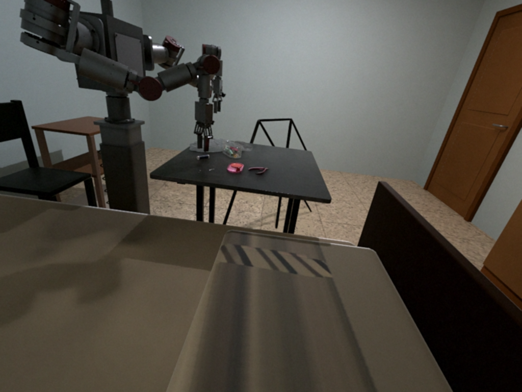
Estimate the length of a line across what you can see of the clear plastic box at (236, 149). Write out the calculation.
Physical size: about 15.1 cm
Opposite edges: (222, 149), (251, 149)
Size in pixels = 251 - 222 = 29 px
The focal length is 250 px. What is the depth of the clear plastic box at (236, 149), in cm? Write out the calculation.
Depth = focal length * physical size / size in pixels = 250 * 15.1 / 29 = 130.2 cm
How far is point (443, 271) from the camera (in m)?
0.611
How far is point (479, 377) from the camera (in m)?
0.480
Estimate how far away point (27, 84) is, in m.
1.929
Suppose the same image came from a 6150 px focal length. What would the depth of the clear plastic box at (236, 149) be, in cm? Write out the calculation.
Depth = focal length * physical size / size in pixels = 6150 * 15.1 / 29 = 3202.2 cm
